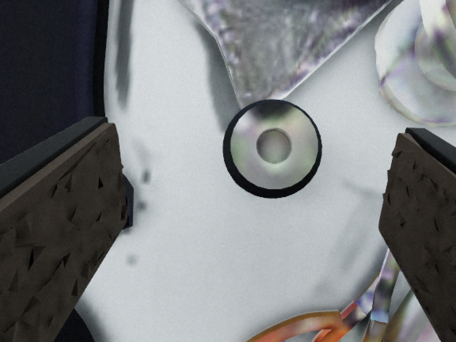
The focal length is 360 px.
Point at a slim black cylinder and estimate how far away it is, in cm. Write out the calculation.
Location: (268, 164)
Edge pixels: (222, 148), (322, 148)
Size in pixels = 322 − 222 = 100 px
Physical size ≈ 3.4 cm
Distance from the camera = focal length × physical size ÷ size in pixels = 360 × 3.4 ÷ 100 = 12.2 cm
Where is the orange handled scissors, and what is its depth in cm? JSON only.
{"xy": [379, 291], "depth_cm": 20.0}
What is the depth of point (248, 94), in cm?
19.1
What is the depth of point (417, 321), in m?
0.189
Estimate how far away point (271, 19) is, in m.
0.183
